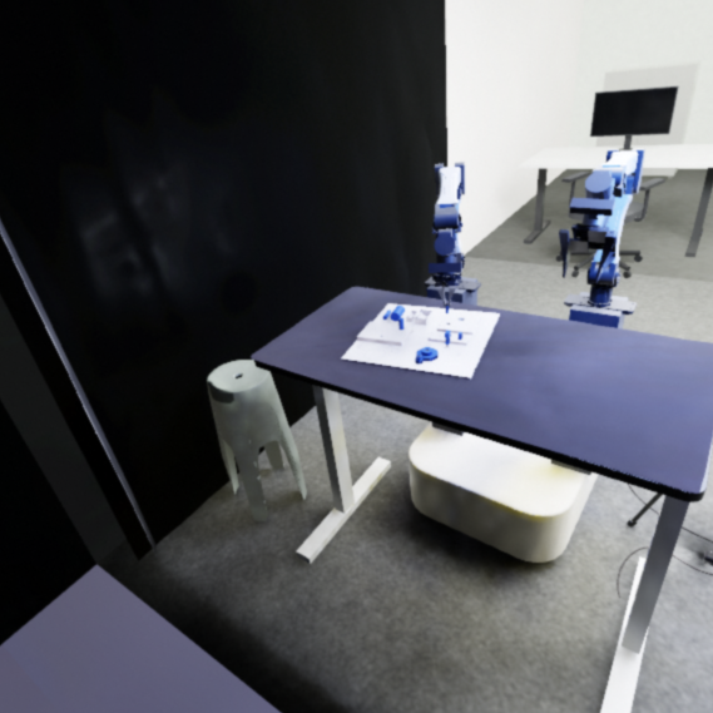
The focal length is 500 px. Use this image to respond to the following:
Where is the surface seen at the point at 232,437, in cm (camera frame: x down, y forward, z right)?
(33.4, 201.2, -50.7)

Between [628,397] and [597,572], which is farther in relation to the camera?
[597,572]

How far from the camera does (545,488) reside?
183.5cm

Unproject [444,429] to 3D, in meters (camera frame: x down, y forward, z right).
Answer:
(0.315, 2.159, 0.378)

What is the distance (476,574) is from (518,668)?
34.7 centimetres

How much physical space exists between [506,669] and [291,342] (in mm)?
1252

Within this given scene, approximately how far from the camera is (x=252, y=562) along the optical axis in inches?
80.28

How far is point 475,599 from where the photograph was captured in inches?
71.24

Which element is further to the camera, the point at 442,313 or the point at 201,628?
the point at 201,628

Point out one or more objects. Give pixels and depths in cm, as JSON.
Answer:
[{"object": "stool", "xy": [241, 391], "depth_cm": 191.3}, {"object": "white task board", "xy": [380, 335], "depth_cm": 154.5}]

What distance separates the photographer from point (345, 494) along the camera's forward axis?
84.09 inches

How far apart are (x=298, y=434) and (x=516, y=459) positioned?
1208 millimetres

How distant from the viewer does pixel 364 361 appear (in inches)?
57.01

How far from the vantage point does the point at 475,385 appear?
129.9 cm

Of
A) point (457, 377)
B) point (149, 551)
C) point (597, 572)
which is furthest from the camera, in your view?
point (149, 551)

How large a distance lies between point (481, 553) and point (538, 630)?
1.110 ft

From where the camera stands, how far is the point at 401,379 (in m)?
1.360

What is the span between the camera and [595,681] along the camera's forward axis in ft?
5.078
